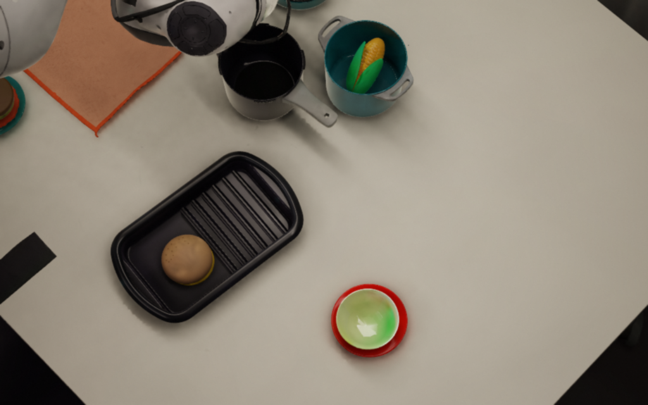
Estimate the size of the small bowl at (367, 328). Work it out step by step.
True size: about 8.1 cm
Edge pixels: (345, 341), (389, 297)
Apparent size = sqrt((389 - 345)^2 + (341 - 297)^2) = 62 px
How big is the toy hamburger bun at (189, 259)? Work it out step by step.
True size: about 6.7 cm
Edge pixels: (161, 259), (212, 259)
Apparent size = 212 - 161 = 51 px
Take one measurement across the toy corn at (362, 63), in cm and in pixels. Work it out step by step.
True size: about 4.1 cm
Edge pixels: (352, 58), (379, 72)
Apparent size = sqrt((379 - 352)^2 + (72 - 58)^2) = 30 px
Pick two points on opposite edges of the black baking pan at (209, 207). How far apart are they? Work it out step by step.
True size: about 25.8 cm
Edge pixels: (129, 294), (284, 178)
Apparent size = sqrt((284 - 129)^2 + (294 - 178)^2) = 194 px
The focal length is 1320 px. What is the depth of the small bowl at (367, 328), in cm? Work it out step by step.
Distance = focal length * true size / apparent size = 1320 * 8.1 / 62 = 172.5 cm
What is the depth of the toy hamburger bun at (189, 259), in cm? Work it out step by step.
Distance = focal length * true size / apparent size = 1320 * 6.7 / 51 = 173.4 cm
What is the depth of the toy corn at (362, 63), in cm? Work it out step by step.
Distance = focal length * true size / apparent size = 1320 * 4.1 / 30 = 180.4 cm
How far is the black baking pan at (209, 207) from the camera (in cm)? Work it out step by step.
Distance = focal length * true size / apparent size = 1320 * 25.8 / 194 = 175.5 cm
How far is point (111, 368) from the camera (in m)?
1.719
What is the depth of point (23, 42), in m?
1.446
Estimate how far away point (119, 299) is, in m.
1.752
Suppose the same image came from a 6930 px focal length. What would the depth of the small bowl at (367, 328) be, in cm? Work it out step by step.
Distance = focal length * true size / apparent size = 6930 * 8.1 / 62 = 905.4 cm
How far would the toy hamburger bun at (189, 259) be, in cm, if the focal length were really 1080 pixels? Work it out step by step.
Distance = focal length * true size / apparent size = 1080 * 6.7 / 51 = 141.9 cm
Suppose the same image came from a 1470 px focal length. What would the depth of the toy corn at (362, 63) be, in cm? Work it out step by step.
Distance = focal length * true size / apparent size = 1470 * 4.1 / 30 = 200.9 cm
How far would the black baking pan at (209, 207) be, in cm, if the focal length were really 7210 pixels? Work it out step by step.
Distance = focal length * true size / apparent size = 7210 * 25.8 / 194 = 958.9 cm
